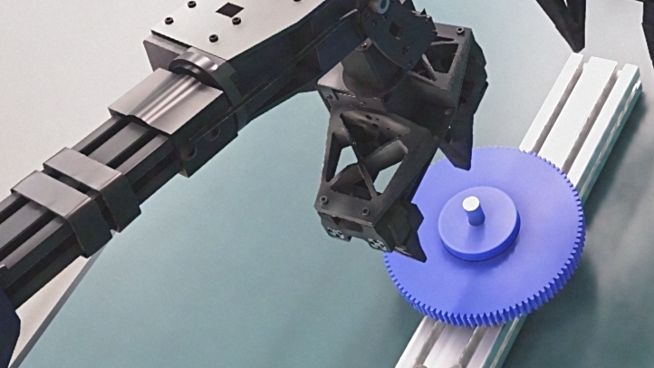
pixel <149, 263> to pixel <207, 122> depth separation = 46 centimeters
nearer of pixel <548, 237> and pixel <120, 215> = Pixel <120, 215>
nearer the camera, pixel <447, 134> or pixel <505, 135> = Pixel <447, 134>
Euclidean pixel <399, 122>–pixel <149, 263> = 40 centimeters
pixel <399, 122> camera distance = 60 centimeters
